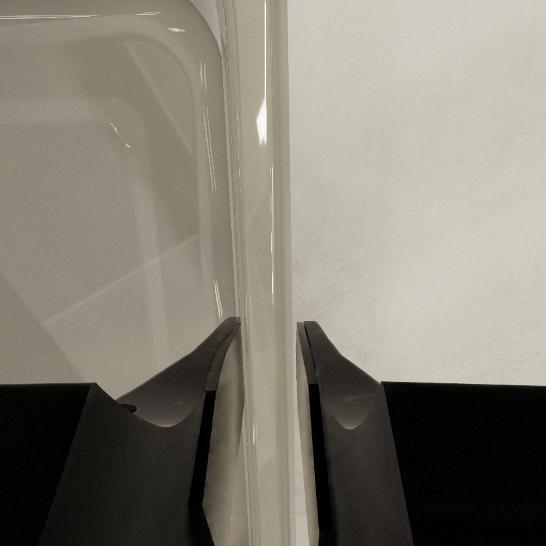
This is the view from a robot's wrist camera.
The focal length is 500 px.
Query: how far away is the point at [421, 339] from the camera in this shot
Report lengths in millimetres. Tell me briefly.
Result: Relative to the camera, the point at [421, 339] sits at a depth of 222 mm.
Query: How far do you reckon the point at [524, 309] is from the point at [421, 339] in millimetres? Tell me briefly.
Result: The point at [524, 309] and the point at [421, 339] sit about 45 mm from each other.
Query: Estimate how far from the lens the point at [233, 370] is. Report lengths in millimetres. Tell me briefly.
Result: Measured from the camera, the point at [233, 370] is 115 mm away.
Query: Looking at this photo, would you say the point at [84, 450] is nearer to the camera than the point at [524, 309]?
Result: Yep
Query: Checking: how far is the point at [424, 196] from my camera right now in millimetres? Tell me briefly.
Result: Looking through the camera, the point at [424, 196] is about 204 mm away.
